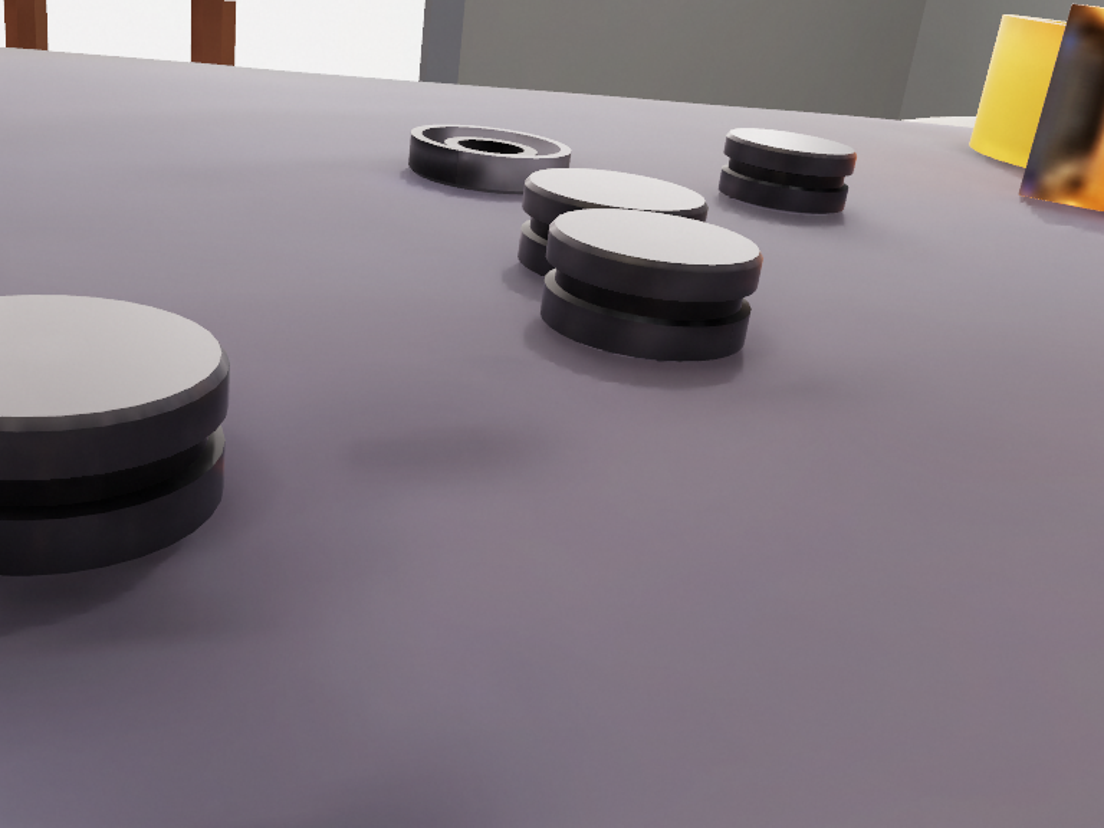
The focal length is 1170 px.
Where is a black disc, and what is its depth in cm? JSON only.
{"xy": [706, 272], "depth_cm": 17.0}
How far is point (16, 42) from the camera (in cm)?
108.5
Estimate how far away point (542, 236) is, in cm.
21.0
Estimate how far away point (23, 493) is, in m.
0.101
